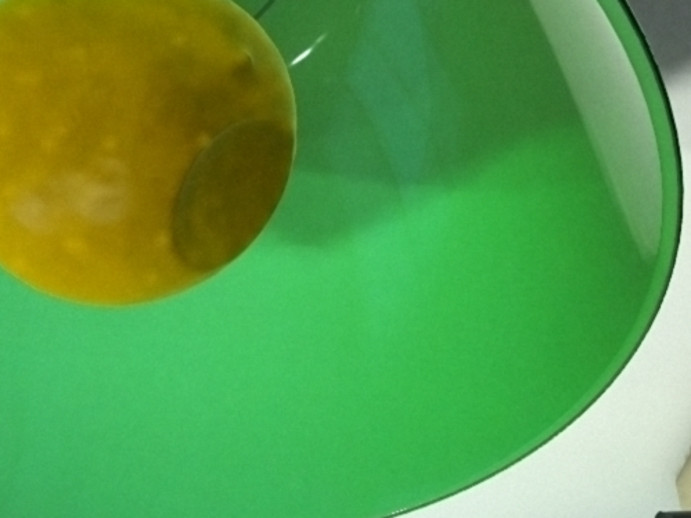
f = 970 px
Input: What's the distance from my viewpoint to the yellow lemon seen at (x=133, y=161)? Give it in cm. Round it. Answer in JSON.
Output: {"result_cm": 14}
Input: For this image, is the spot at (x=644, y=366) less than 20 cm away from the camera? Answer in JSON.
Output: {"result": false}
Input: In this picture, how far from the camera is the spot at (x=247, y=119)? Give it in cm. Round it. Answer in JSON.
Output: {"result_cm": 15}
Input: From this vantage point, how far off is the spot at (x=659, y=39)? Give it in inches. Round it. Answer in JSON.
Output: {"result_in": 7}
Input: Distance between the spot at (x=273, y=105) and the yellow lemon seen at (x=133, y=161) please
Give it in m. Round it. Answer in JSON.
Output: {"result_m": 0.03}
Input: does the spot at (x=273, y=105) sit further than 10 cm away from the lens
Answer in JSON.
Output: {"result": true}
